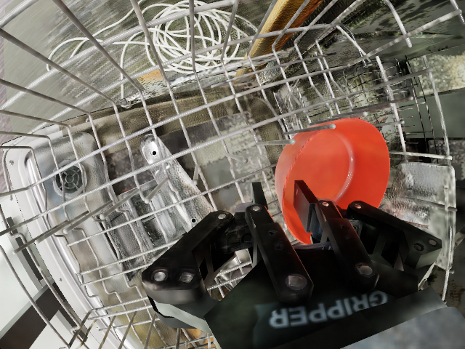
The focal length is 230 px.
horizontal and vertical gripper correction for the dishwasher wire rack @ (418,189)	0.181 m to the right; 0.017 m down
hand lateral shift for the point at (51,247)	0.270 m to the left
the point at (140,103) relative to gripper	0.197 m to the left; 0.058 m up; 0.254 m forward
vertical error from the gripper axis to the point at (51,247), wrist view	0.099 m down
side shift to align with the point at (342,187)	0.090 m to the right
